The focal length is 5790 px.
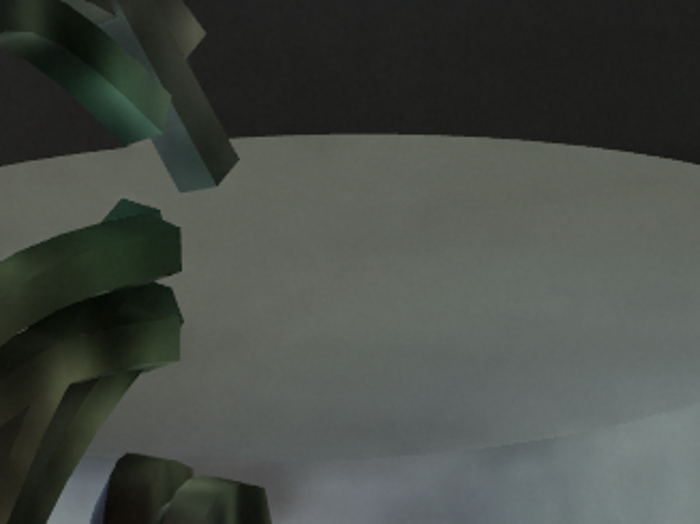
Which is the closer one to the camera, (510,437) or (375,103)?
(510,437)

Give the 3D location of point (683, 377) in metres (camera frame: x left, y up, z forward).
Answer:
(-0.030, -0.010, 0.516)

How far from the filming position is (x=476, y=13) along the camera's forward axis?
82.3 cm

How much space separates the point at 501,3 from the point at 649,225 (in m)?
0.262

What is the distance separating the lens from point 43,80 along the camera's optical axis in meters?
0.845

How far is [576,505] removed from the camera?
19.92 inches

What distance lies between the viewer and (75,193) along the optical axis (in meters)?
0.582

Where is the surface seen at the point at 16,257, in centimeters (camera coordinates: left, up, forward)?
(2.7, 0.0, 47.4)

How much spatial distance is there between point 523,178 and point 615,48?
0.788 ft

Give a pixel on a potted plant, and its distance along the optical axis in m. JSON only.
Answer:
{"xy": [315, 424], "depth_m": 0.508}

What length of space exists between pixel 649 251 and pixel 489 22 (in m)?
0.272

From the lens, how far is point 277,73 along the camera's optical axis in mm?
834

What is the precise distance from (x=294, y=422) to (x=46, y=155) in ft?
1.126

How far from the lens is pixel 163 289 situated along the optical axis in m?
0.501

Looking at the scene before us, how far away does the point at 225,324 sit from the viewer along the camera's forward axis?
0.536 meters

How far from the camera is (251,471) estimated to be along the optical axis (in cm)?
50.0
